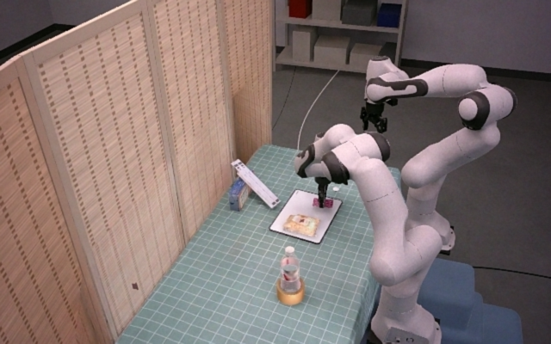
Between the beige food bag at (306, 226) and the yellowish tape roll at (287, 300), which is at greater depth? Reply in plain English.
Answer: Farther: the beige food bag
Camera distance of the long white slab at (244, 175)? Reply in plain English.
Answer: That's 2.20 m.
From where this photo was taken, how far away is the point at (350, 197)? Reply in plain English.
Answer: 2.25 m.
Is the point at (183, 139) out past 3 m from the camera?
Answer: no
